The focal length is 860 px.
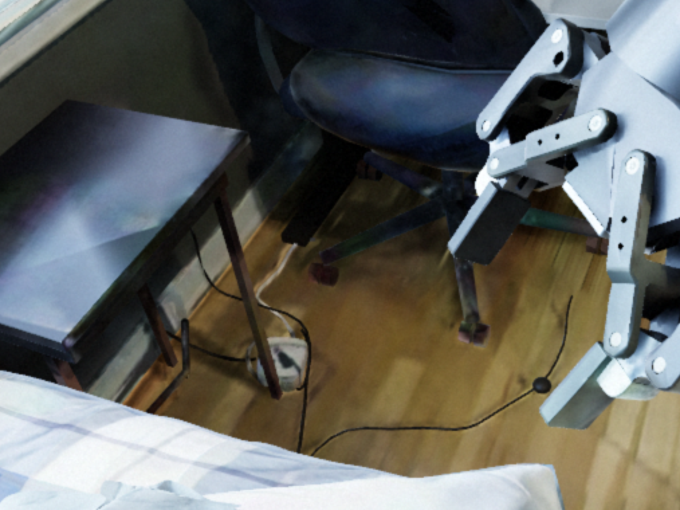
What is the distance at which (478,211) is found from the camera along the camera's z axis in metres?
0.36

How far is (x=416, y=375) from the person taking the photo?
1843mm

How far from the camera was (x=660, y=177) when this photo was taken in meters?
0.28

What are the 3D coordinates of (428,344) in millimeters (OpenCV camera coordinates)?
(196, 197, 1902)

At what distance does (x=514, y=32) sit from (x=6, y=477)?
3.376 ft

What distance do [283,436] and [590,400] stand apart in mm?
1521

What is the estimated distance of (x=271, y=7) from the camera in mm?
1602

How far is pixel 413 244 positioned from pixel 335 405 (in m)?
0.52

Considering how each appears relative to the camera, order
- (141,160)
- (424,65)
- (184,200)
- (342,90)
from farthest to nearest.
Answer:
(342,90)
(424,65)
(141,160)
(184,200)

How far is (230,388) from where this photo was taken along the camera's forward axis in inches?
74.23

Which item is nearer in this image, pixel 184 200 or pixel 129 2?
pixel 184 200

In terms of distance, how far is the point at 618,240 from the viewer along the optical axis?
280mm

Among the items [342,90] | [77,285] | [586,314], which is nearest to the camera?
[77,285]

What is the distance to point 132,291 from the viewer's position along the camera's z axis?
1.24m

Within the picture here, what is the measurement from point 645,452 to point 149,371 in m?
1.07

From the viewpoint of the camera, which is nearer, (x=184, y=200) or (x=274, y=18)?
(x=184, y=200)

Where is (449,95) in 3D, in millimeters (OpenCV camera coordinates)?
(191, -276, 1497)

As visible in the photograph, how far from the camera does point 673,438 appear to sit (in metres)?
1.65

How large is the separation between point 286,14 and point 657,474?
43.14 inches

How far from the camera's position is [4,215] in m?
1.30

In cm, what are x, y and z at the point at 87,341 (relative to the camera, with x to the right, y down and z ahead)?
(-34.0, 11.7, 117.4)

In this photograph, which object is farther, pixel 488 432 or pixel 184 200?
pixel 488 432

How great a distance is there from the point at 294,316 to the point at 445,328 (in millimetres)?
356
